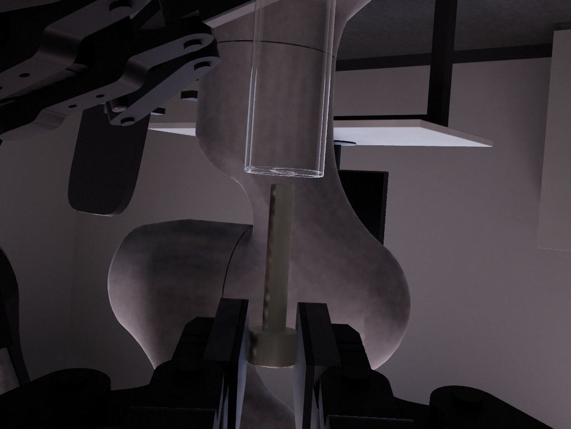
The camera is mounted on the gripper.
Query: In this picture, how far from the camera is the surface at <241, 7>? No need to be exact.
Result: Its depth is about 17cm.
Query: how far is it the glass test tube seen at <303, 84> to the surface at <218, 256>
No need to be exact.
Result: About 37cm apart.
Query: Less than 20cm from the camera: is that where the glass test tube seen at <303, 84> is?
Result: yes
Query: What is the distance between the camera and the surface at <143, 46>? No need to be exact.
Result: 18cm.
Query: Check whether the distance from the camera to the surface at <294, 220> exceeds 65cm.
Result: no
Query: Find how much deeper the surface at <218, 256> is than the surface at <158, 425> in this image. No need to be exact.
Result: Around 42cm, I think.
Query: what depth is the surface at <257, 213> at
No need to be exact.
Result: Somewhere near 49cm.
